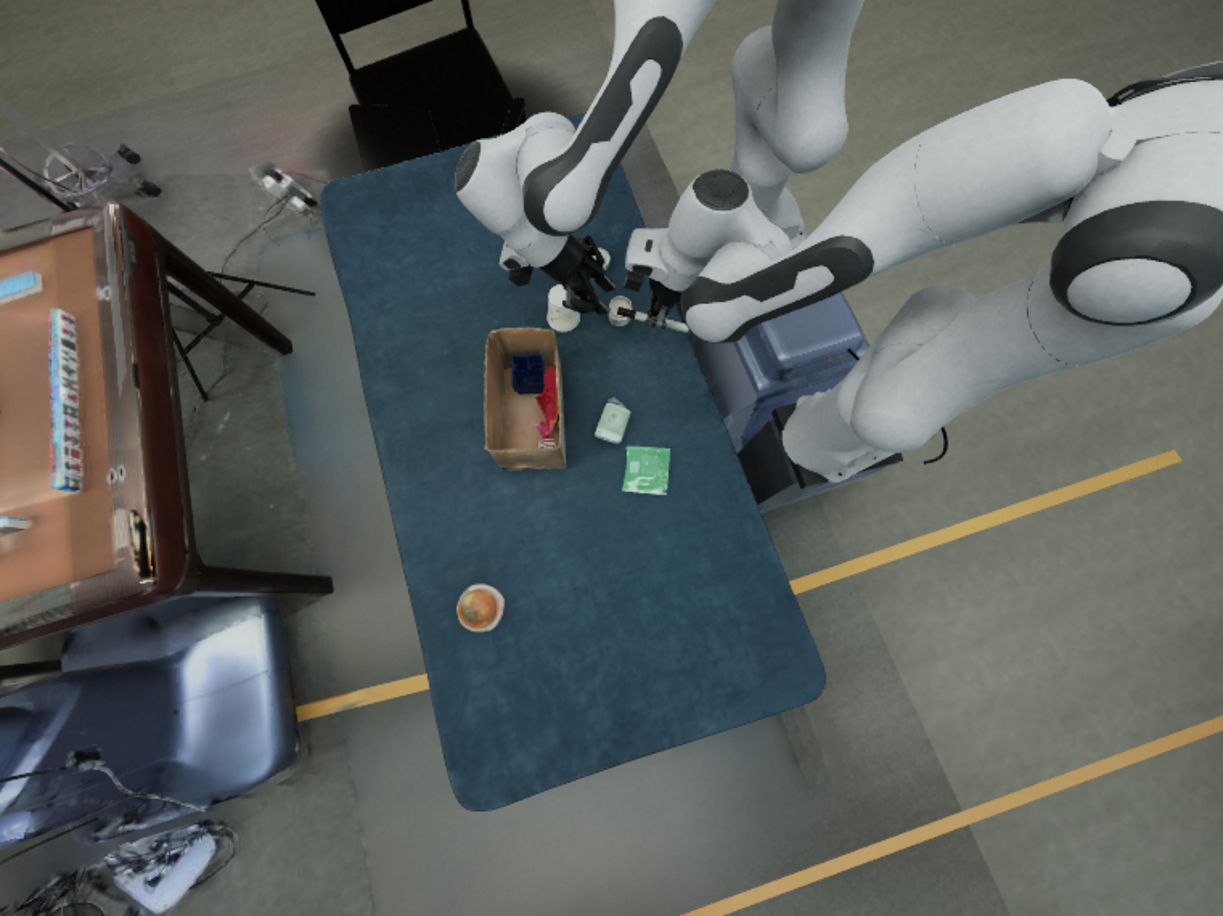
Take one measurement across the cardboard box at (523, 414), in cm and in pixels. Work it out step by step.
Real size ≈ 27.6 cm
Edge pixels: (520, 327), (526, 468)
Size in the image = √((526 − 520)² + (468 − 327)²) = 141 px
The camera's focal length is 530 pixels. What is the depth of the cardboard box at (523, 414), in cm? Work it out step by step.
Depth = focal length × real size ÷ size in the image = 530 × 27.6 ÷ 141 = 103.7 cm
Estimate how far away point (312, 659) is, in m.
1.727
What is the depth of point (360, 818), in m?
1.603
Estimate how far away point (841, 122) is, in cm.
80.2
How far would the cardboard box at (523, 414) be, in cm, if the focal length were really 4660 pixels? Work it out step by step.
Depth = focal length × real size ÷ size in the image = 4660 × 27.6 ÷ 141 = 912.2 cm
